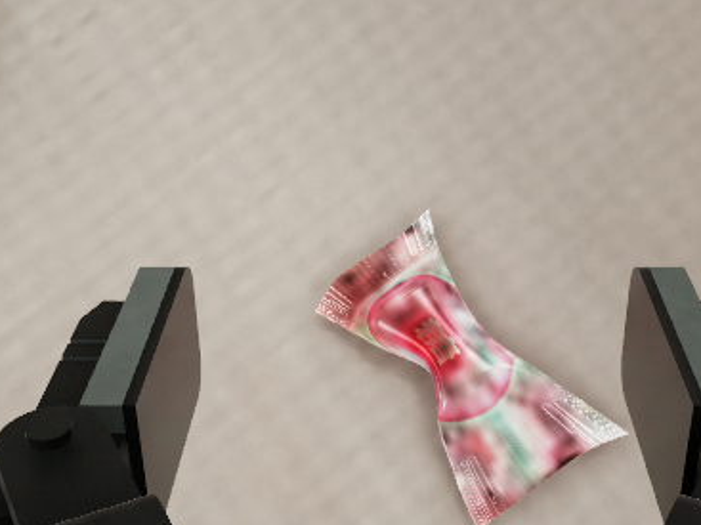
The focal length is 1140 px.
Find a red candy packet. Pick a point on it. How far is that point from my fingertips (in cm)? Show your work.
Where the fingertips would meet: at (411, 323), depth: about 16.9 cm
Red candy packet: at (518, 445), depth: about 33.1 cm
Ahead = object depth - fingertip depth = 33.1 - 16.9 = 16.2 cm
Right of the fingertips: about 3.3 cm
Down from the fingertips: about 4.3 cm
Distance = sqrt(ahead^2 + right^2 + down^2) = sqrt(16.2^2 + 3.3^2 + 4.3^2) = 17.1 cm
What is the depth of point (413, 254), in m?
0.340
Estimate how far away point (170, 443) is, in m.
0.152
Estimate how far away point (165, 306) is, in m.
0.152
